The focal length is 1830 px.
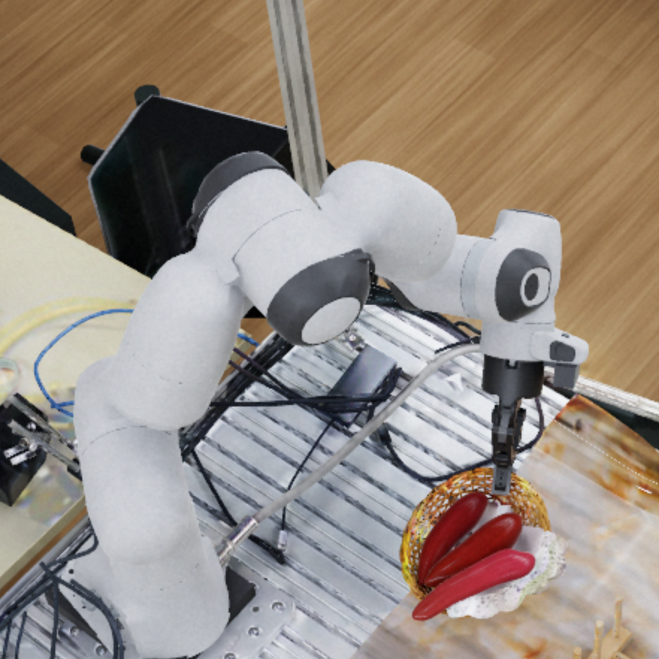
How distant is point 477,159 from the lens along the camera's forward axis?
3.788 meters

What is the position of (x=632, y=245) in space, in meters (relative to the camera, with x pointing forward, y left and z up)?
(3.609, -0.599, 0.165)

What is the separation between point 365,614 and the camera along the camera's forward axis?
2300 millimetres

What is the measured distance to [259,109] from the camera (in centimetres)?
392.8

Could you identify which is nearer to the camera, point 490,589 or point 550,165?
point 490,589

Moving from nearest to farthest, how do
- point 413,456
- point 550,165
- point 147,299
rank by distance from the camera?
point 147,299 → point 413,456 → point 550,165

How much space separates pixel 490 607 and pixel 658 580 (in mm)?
265

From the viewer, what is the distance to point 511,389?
2.212 meters

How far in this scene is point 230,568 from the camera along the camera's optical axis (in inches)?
91.55

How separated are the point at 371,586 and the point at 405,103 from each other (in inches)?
70.47

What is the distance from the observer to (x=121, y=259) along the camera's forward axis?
2.942 meters

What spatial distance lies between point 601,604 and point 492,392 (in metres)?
0.302

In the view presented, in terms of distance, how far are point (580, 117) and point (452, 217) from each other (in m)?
1.974

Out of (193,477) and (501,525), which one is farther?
(193,477)

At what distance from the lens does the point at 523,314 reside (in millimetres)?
2134

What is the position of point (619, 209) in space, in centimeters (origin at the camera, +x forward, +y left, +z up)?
(367.0, -58.2, 24.0)

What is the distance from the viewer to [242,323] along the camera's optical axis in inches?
140.25
